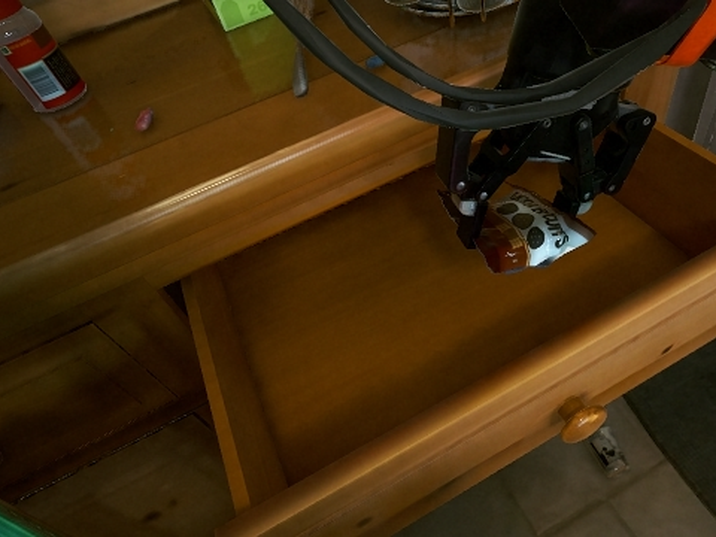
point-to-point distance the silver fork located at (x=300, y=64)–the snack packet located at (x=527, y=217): 0.242 metres
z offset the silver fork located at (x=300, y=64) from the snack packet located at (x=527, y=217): 0.101 metres
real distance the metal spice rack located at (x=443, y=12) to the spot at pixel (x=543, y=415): 0.351 metres
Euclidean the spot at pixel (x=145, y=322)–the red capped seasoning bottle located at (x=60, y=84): 0.236 metres
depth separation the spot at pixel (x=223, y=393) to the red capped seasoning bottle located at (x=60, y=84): 0.080 metres
